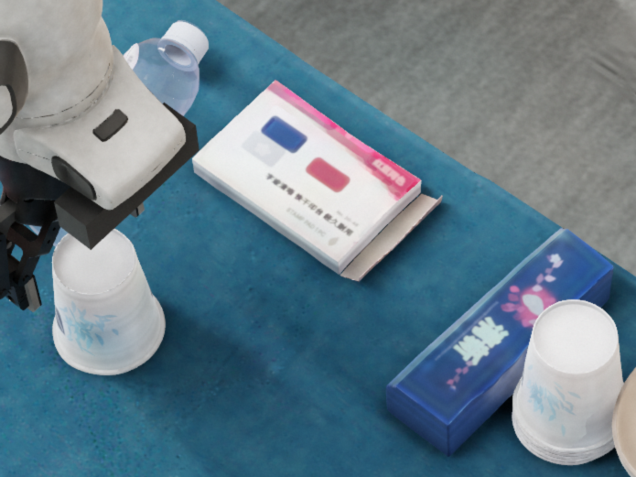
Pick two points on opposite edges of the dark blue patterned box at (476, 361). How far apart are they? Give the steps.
Actual size ≈ 16.7 cm
Endpoints: (410, 428), (592, 248)
Apparent size = √((592 - 410)² + (428 - 248)²) = 256 px
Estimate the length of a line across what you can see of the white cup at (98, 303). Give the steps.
Actual size ≈ 6.7 cm
Endpoints: (54, 307), (155, 298)
Apparent size = √((155 - 54)² + (307 - 298)²) = 101 px
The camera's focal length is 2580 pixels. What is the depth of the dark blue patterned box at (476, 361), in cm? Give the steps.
Depth = focal length · actual size / apparent size = 2580 · 16.7 / 256 = 168.3 cm
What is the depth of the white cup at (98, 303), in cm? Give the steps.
Depth = focal length · actual size / apparent size = 2580 · 6.7 / 101 = 171.1 cm
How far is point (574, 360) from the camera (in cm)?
157.0
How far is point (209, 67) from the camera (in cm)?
181.0
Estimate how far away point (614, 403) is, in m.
1.607
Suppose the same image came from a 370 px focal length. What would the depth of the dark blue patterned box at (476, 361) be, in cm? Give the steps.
Depth = focal length · actual size / apparent size = 370 · 16.7 / 256 = 24.1 cm
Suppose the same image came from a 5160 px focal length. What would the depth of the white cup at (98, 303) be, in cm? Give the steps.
Depth = focal length · actual size / apparent size = 5160 · 6.7 / 101 = 342.3 cm
